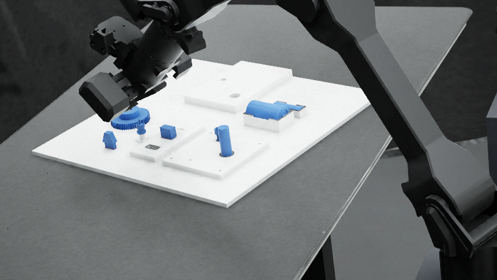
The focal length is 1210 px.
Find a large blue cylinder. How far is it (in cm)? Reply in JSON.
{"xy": [275, 111], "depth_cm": 177.4}
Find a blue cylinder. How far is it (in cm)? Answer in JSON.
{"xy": [226, 151], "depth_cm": 170.6}
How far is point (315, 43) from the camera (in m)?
2.10
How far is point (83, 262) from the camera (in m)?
1.53
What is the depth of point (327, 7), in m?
1.32
